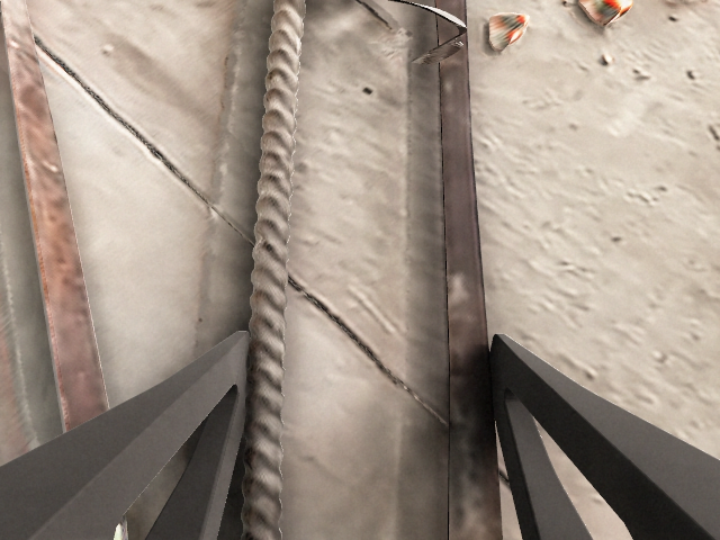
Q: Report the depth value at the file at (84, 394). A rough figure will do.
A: 11 centimeters
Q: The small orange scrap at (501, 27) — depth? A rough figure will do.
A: 14 centimeters
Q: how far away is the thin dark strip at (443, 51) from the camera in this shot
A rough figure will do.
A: 12 centimeters
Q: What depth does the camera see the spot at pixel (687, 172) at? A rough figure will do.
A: 13 centimeters
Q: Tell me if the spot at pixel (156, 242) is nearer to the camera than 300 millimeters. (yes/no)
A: yes
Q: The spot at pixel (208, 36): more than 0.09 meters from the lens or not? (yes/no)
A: yes
